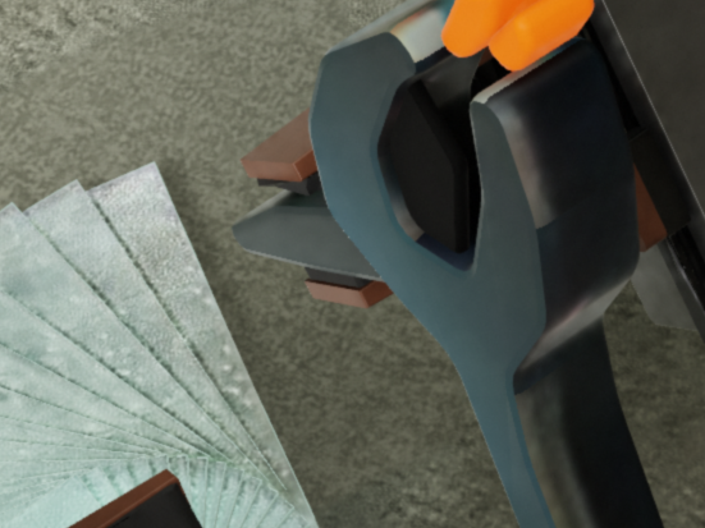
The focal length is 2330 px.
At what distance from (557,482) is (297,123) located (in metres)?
0.100

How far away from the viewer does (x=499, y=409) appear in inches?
16.99

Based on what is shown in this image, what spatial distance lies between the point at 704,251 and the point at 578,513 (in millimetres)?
88

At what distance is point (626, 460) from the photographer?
0.445 metres

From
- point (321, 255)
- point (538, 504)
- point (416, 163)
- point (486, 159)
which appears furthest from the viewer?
point (321, 255)

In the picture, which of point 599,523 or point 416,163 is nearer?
point 416,163

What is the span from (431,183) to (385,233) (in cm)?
2.3

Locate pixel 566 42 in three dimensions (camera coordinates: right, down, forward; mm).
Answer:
(35, -36, 380)

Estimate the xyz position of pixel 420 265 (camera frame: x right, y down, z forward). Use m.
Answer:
(0.012, 0.000, 0.426)

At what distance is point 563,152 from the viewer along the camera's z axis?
38.0 centimetres

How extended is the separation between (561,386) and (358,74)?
2.82 inches

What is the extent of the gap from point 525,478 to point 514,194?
0.255 ft

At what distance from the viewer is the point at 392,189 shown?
16.60 inches

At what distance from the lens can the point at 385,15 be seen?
0.410 meters

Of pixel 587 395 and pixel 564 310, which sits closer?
pixel 564 310

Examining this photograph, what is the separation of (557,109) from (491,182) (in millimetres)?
17

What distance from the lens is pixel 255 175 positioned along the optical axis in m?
0.485

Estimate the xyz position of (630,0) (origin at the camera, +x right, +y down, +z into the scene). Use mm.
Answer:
(58, -55, 486)

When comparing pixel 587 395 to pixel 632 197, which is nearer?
pixel 632 197

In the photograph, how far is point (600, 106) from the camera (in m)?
0.381

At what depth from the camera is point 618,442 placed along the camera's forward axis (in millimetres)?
443

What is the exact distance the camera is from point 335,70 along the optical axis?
0.410 meters

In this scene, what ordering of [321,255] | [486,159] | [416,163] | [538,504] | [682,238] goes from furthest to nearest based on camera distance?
[682,238] > [321,255] > [538,504] > [416,163] > [486,159]
